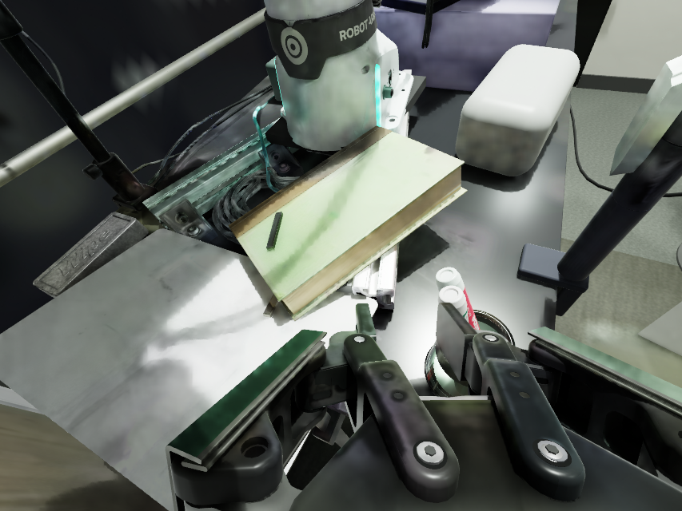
<question>From the camera's point of view, is the green book at (312,236) or the grey cable coil at (233,192) farther away?
a: the grey cable coil
b: the green book</question>
<answer>a</answer>
<question>What's the distance to the white case at (508,94) from the camera position?
a: 78.9 cm
b: 36.8 cm
c: 169.4 cm
d: 17.1 cm</question>
<answer>b</answer>
<question>Estimate the camera's range to point (284,83).
a: 39.6 cm
b: 22.4 cm</question>
<answer>a</answer>
<question>What depth does the camera see point (294,444) at?
a: 5.7 cm
b: 10.3 cm</question>
<answer>b</answer>
<question>Depth ordering question: point (193,261) in front of point (606,326) relative to the camera?
a: Yes
b: No</question>
<answer>a</answer>
